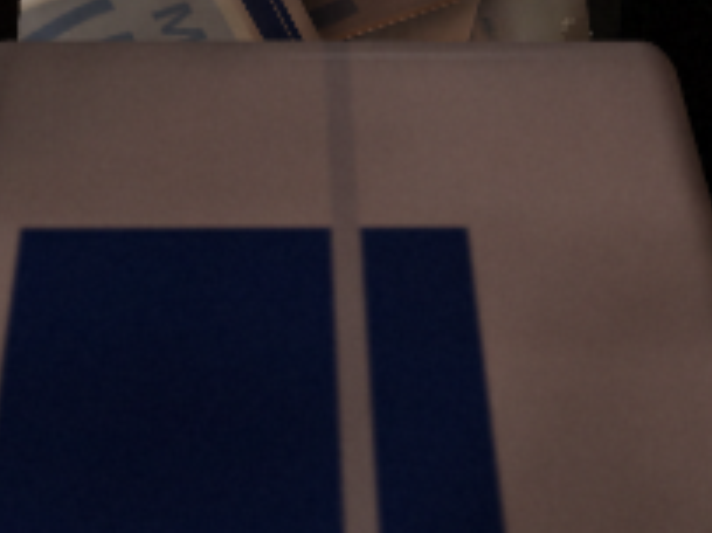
How far off is the point at (678, 233) from whoever took this picture?
Options: 0.138 meters | 0.086 meters
Answer: 0.086 meters
Camera distance of the point at (113, 405)?
Options: 0.130 meters | 0.077 meters | 0.046 meters | 0.027 meters
Answer: 0.077 meters
What is the distance between the camera and the point at (503, 36)?
Options: 0.413 meters | 0.799 meters
Answer: 0.413 meters
At what distance from the camera does the point at (50, 106) appear?
Options: 0.064 meters | 0.091 meters
Answer: 0.091 meters
What depth would a depth sensor at the camera report for the point at (520, 327)?
Options: 0.125 meters | 0.081 meters
Answer: 0.081 meters
Is the gap between the camera and the point at (562, 520) smaller than 0.04 meters?
Options: Yes | No
Answer: No
the depth at the point at (405, 359)?
Options: 0.056 meters | 0.027 meters | 0.080 meters | 0.039 meters
Answer: 0.080 meters
